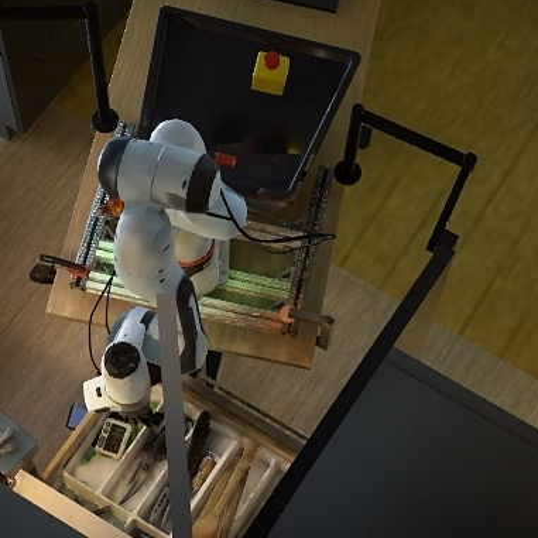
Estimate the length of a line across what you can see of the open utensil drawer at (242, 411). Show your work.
Physical size ≈ 6.7 cm
Endpoints: (233, 427), (248, 401)
Apparent size = √((248 - 233)² + (427 - 401)²) = 30 px
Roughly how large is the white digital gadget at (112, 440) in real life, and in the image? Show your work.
Physical size ≈ 8.7 cm
Endpoints: (107, 457), (119, 419)
Apparent size = √((119 - 107)² + (457 - 419)²) = 40 px
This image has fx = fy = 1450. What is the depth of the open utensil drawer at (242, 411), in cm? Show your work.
Depth = focal length × physical size / apparent size = 1450 × 6.7 / 30 = 323.8 cm
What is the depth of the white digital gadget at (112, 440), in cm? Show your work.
Depth = focal length × physical size / apparent size = 1450 × 8.7 / 40 = 315.4 cm
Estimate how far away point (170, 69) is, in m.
3.24
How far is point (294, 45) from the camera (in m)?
3.27
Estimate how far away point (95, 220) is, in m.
3.22
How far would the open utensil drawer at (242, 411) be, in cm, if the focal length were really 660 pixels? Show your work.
Depth = focal length × physical size / apparent size = 660 × 6.7 / 30 = 147.4 cm
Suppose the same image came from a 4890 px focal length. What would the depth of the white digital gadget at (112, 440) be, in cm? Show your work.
Depth = focal length × physical size / apparent size = 4890 × 8.7 / 40 = 1063.6 cm
